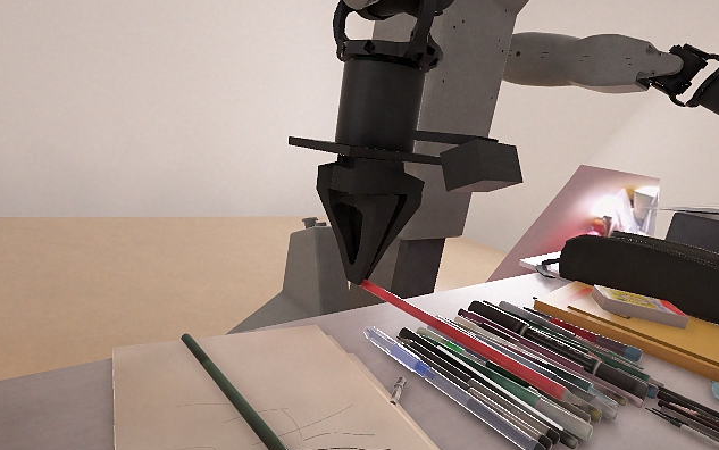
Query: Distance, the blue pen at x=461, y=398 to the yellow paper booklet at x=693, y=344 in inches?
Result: Roughly 10.7 inches.
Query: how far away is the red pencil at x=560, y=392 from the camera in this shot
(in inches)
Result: Roughly 8.3 inches.
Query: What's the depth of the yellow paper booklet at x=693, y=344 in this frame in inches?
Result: Roughly 14.9 inches.
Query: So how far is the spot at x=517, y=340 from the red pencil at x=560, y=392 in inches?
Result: Roughly 5.2 inches.
